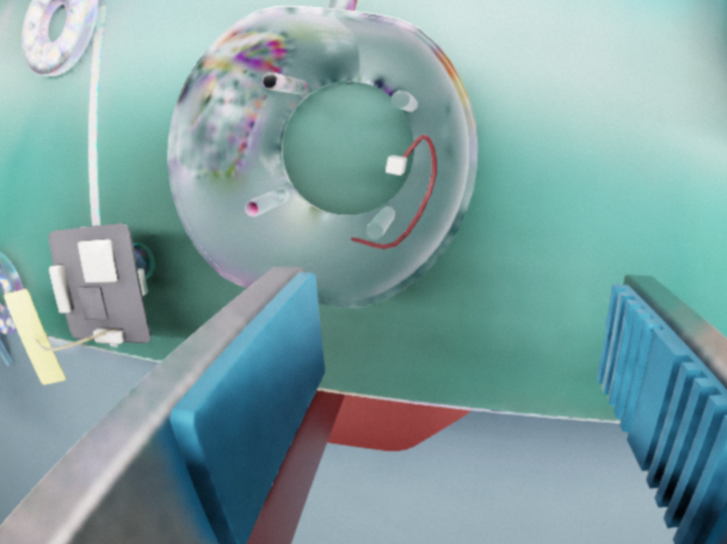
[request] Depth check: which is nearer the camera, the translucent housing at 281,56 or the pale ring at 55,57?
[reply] translucent housing
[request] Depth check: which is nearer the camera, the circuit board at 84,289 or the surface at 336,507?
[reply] circuit board at 84,289
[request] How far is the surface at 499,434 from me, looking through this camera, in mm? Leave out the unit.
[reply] 1056
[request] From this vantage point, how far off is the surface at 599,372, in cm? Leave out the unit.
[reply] 7.8
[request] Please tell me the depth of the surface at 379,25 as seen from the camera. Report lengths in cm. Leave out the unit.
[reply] 8.9
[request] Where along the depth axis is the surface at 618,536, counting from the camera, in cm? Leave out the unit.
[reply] 110.5
